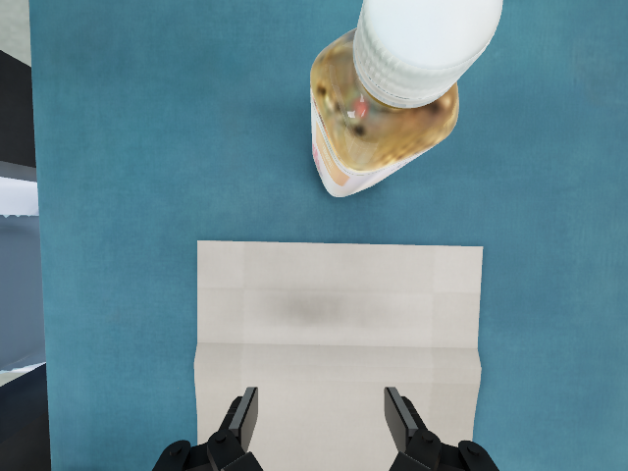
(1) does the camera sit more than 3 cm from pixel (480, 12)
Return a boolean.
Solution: true
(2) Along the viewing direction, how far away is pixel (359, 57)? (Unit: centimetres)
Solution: 7.8 cm
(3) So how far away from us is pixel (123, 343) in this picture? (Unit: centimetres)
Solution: 25.1 cm
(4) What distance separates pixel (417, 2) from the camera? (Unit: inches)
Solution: 2.5 in
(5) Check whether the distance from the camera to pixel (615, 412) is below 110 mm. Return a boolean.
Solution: false
